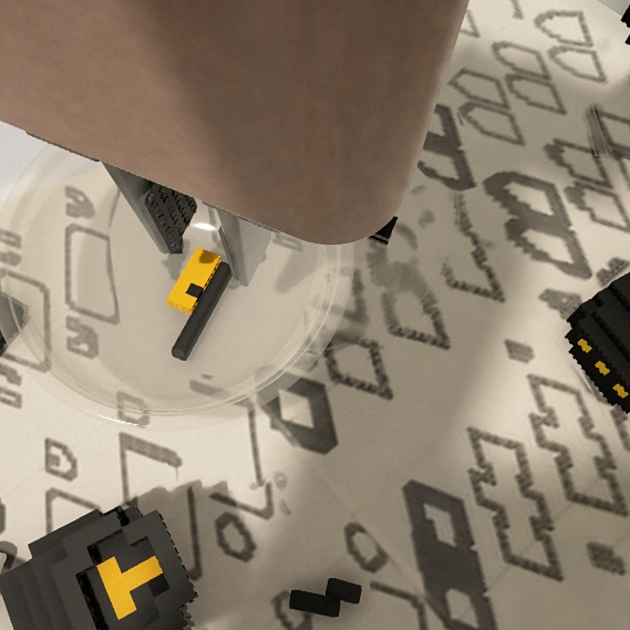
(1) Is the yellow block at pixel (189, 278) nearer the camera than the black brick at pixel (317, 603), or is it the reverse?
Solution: black brick
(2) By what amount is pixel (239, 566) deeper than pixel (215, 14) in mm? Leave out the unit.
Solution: 173
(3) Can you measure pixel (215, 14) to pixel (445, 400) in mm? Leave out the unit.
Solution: 240
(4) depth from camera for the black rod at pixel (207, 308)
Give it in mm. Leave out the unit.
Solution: 318
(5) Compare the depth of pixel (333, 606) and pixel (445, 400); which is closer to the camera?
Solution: pixel (333, 606)
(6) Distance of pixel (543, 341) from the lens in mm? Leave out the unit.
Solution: 332
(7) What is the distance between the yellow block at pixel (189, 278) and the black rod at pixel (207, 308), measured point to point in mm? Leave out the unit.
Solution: 18
